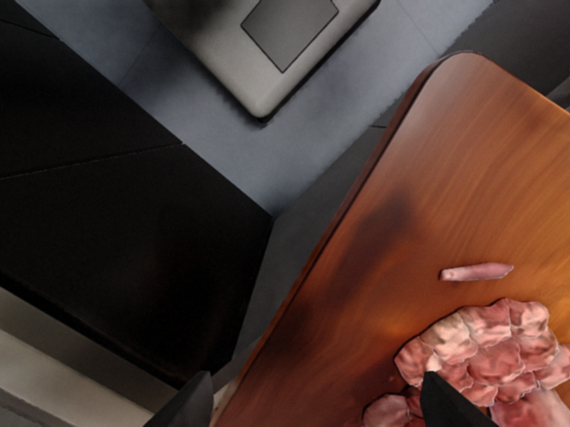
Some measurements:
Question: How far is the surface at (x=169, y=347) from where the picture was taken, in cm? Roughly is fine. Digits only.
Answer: 36

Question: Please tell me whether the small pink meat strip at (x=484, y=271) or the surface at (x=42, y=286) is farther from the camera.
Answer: surface at (x=42, y=286)

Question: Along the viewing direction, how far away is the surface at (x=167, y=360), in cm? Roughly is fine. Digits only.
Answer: 34

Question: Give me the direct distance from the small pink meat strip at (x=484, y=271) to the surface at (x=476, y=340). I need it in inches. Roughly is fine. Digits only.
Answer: 2

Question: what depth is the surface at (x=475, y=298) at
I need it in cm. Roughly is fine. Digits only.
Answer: 18

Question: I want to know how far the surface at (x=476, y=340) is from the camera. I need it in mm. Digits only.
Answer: 184

